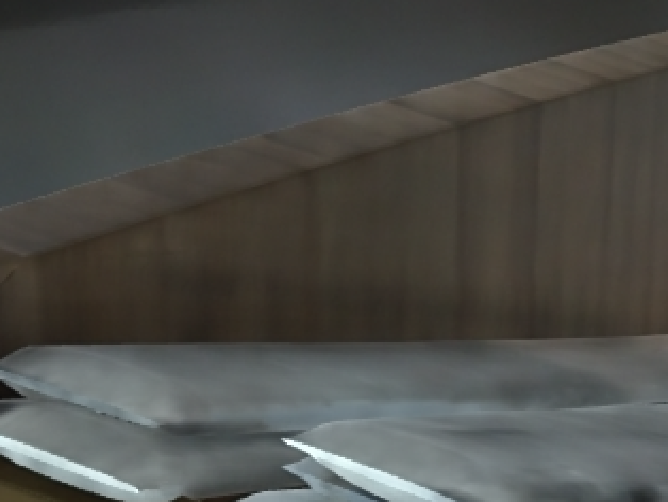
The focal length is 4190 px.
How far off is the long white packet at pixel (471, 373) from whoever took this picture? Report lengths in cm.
36.7 centimeters
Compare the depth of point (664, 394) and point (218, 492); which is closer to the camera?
point (218, 492)
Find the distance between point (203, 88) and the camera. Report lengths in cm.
125.2 centimeters
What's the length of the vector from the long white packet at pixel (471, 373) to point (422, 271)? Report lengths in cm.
1.9 centimeters
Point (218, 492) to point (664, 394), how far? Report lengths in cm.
11.2 centimeters
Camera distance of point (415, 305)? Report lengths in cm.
38.4 centimeters
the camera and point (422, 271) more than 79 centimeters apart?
no
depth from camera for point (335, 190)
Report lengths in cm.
35.8 centimeters
